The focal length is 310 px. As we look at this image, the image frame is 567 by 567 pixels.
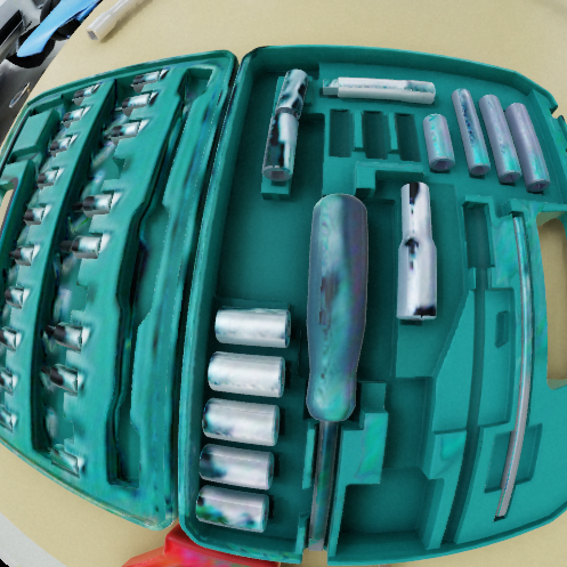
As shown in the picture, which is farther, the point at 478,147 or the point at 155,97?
the point at 155,97

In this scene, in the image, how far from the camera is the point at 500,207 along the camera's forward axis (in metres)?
0.113

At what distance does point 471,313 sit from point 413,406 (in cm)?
4.5

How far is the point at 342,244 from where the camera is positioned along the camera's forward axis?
0.106 meters

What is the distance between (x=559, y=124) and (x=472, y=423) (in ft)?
0.547

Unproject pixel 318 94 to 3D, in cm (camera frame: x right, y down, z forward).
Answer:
(1.8, -9.6, 13.4)

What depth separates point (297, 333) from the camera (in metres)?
0.120

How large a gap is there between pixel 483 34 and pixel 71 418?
14.69 inches

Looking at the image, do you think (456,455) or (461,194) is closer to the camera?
(456,455)

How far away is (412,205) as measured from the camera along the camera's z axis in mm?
108

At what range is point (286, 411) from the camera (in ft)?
0.379

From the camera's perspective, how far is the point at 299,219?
5.17 inches

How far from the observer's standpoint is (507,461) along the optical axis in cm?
9.0

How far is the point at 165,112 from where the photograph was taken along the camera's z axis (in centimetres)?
13.5

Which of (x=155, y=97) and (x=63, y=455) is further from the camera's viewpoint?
(x=155, y=97)

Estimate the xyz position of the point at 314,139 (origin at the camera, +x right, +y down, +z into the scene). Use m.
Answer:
(0.015, -0.070, 0.137)

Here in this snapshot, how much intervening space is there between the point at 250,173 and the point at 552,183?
0.162 metres
